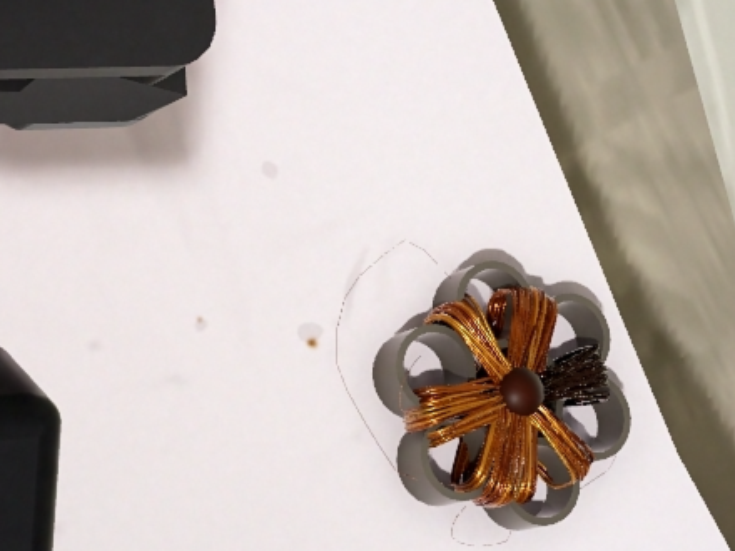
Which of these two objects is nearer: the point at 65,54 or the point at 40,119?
the point at 65,54

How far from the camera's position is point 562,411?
68.0 cm

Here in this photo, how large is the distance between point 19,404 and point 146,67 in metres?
0.05

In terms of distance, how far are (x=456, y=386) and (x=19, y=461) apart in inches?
14.36

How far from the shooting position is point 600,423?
69.8 cm

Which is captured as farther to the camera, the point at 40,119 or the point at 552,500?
the point at 552,500

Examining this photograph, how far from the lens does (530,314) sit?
0.68m

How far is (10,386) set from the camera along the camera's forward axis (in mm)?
308

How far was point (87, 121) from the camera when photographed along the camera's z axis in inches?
14.21

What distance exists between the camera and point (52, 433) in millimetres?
306

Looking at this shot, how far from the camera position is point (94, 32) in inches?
13.14

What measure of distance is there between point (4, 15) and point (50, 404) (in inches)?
2.00

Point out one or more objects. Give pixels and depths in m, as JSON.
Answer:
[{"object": "copper-wound grey flower ring", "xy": [522, 393], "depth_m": 0.671}]

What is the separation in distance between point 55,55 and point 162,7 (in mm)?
15

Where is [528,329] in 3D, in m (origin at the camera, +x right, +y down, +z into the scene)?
(0.039, 0.013, 0.677)

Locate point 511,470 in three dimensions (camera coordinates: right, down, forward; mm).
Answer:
(35, 47, 667)

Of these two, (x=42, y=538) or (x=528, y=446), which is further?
(x=528, y=446)

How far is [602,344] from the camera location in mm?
689
